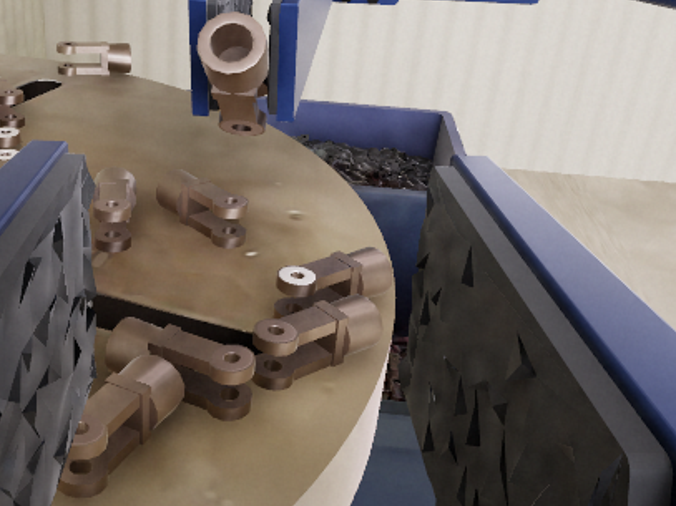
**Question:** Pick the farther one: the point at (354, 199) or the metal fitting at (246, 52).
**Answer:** the point at (354, 199)

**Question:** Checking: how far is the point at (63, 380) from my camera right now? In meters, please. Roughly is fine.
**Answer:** 0.07 m

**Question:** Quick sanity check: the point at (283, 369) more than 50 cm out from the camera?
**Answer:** no

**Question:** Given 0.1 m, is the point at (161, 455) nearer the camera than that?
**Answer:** no

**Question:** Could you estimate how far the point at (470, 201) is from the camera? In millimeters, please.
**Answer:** 77 mm

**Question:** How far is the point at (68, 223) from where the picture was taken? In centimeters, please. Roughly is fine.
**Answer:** 7 cm

